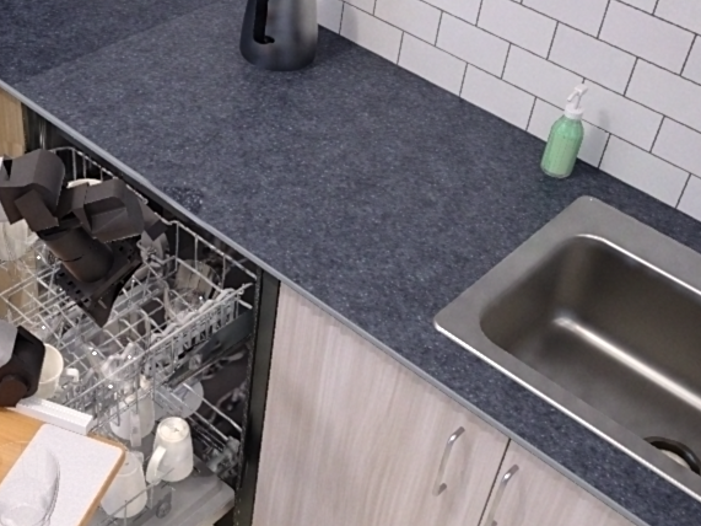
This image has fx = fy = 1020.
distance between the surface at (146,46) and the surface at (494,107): 0.7 m
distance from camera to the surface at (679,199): 1.8 m
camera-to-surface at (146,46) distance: 1.9 m
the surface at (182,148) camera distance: 1.7 m
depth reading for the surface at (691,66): 1.6 m
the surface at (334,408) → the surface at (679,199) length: 0.7 m
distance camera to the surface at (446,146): 1.8 m
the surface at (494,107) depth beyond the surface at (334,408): 0.3 m
